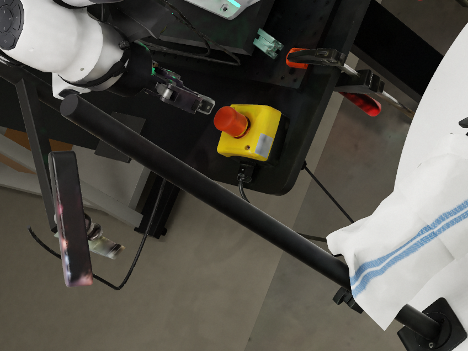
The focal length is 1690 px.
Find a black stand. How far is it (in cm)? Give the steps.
Pixel: (145, 157)
Edge pixels: (203, 202), (216, 182)
Size in the image = √((216 − 203)² + (202 − 182)²) = 24 px
Physical size ≈ 2.7 cm
Depth = focal length × physical size / size in the image = 1690 × 2.7 / 24 = 190.1 cm
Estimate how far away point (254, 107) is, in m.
2.44
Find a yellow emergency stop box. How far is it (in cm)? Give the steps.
Pixel: (261, 126)
Edge pixels: (240, 180), (262, 104)
Size in the image = √((262 − 240)² + (180 − 104)²) = 79 px
Physical size ≈ 11.5 cm
Depth = focal length × physical size / size in the image = 1690 × 11.5 / 79 = 246.0 cm
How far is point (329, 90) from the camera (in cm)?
245.3
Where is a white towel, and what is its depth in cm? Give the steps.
Pixel: (378, 280)
Edge pixels: (390, 194), (450, 262)
Size in the image = √((450 − 390)² + (262 − 194)²) = 91 px
Physical size ≈ 12.1 cm
Depth = focal length × physical size / size in the image = 1690 × 12.1 / 91 = 224.7 cm
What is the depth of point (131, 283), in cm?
373.9
